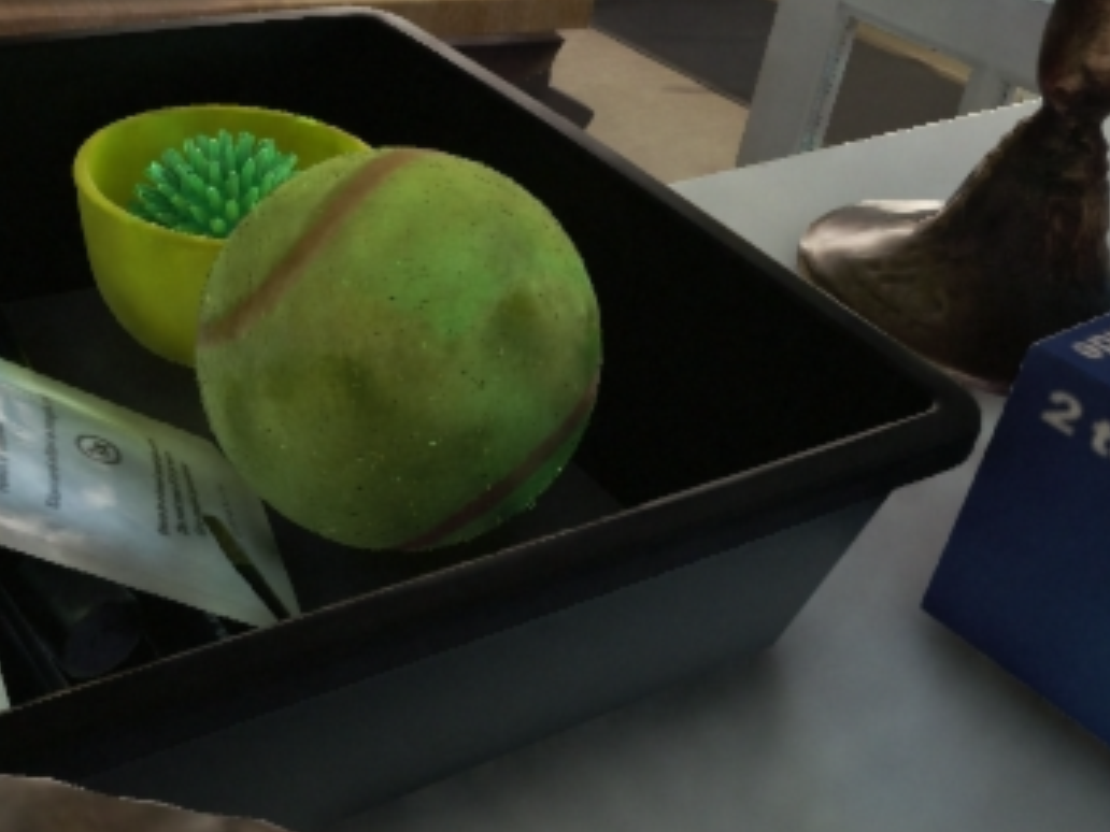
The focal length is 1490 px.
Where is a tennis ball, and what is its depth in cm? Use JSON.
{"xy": [469, 317], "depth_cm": 20.6}
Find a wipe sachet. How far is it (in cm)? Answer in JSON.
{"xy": [124, 520], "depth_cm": 21.4}
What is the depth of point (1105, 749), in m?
0.23
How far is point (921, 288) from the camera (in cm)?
33.3
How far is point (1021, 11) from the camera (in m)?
0.97
